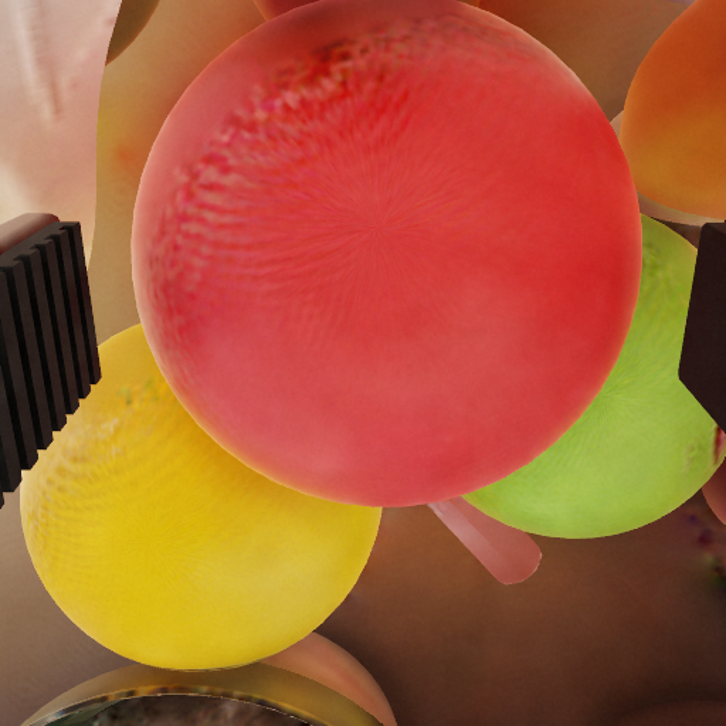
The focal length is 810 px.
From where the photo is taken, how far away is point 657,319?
0.137m

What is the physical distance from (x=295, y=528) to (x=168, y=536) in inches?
0.81

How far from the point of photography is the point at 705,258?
94mm

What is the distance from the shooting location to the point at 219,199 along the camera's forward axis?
0.087m

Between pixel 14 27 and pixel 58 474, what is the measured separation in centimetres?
7.0

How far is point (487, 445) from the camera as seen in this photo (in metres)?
0.094

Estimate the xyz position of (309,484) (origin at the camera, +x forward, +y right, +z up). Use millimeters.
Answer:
(101, -7, -15)

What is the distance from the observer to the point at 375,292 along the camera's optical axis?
82 millimetres

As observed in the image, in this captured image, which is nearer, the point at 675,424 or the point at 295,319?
the point at 295,319

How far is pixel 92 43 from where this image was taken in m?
0.108

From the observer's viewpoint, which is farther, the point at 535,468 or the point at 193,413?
the point at 535,468

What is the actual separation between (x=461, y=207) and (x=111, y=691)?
11.4 cm

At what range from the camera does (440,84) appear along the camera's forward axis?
0.278 feet

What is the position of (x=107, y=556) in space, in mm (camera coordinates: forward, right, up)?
(129, -41, -31)

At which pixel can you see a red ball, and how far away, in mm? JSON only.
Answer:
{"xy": [407, 241], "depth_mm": 81}

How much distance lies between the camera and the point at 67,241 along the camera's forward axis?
0.301ft

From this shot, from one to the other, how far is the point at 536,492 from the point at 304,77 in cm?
8.9

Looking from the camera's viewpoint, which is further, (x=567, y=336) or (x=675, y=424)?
(x=675, y=424)
